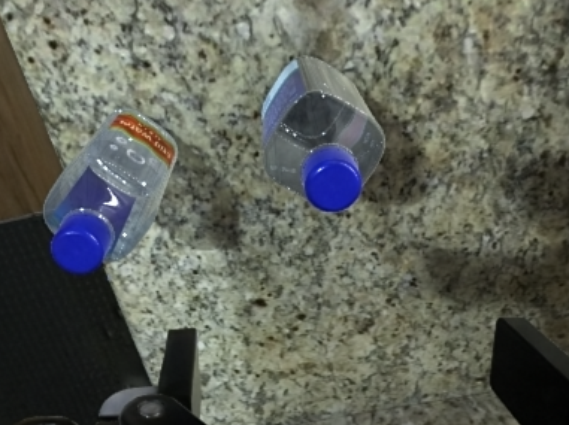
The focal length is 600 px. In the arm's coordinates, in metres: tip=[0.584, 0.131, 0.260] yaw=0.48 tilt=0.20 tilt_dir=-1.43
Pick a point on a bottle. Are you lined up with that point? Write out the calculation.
Bottle: at (96, 184)
Going straight down, the gripper lands at: (298, 134)
Gap right in the image: about -0.119 m
Gap up in the image: about -0.030 m
Image right, in the arm's axes = (cos(yaw), sin(yaw)) = (cos(0.48), sin(0.48)) = (0.887, 0.462)
Image up, in the arm's axes = (-sin(yaw), cos(yaw)) = (-0.462, 0.887)
Move = gap right * image right + gap up * image up = -0.119 * (0.887, 0.462) + (-0.030) * (-0.462, 0.887) = (-0.092, -0.082) m
Goal = tip + move = (0.584, 0.131) + (-0.092, -0.082) = (0.492, 0.049) m
Length of the move = sqrt((-0.092)^2 + (-0.082)^2) = 0.123 m
Lined up (within 0.02 m)? 0.123 >= 0.02, so no
